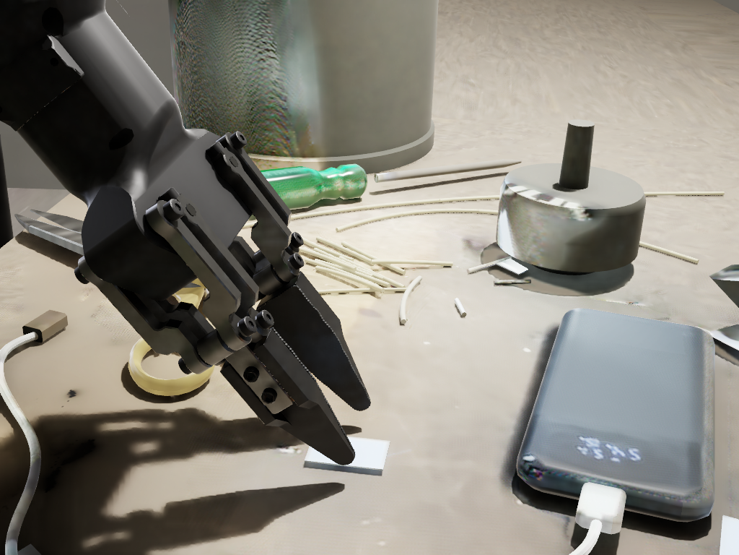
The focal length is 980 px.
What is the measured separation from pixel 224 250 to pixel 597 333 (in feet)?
0.658

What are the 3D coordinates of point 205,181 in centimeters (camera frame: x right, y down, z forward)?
(-5.9, -3.5, 35.3)

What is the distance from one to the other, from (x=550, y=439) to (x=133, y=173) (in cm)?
18.2

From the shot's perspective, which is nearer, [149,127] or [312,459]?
[149,127]

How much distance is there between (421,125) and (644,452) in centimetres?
39.8

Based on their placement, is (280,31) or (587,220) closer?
(587,220)

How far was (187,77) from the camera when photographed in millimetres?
684

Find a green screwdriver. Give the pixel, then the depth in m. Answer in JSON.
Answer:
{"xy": [295, 179], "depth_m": 0.604}

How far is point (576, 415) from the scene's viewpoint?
386 mm

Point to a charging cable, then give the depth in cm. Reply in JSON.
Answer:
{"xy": [47, 325], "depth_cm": 45.1}

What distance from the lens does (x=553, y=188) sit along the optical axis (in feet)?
1.750

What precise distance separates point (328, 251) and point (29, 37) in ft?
0.884

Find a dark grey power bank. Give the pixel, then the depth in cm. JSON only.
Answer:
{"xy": [616, 401], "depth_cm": 39.6}

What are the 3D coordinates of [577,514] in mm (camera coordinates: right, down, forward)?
(72, 81, 335)

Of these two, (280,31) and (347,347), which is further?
(280,31)

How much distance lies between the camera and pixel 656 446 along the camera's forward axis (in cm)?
36.8

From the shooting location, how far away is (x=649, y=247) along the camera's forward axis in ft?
1.893

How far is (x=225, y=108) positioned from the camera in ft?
2.188

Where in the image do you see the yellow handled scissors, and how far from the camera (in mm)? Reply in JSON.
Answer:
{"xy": [147, 384], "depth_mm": 410}

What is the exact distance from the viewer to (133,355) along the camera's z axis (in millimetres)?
426

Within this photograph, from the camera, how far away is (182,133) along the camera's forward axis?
35.2 centimetres

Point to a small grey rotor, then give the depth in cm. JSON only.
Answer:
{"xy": [548, 225], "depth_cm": 51.2}
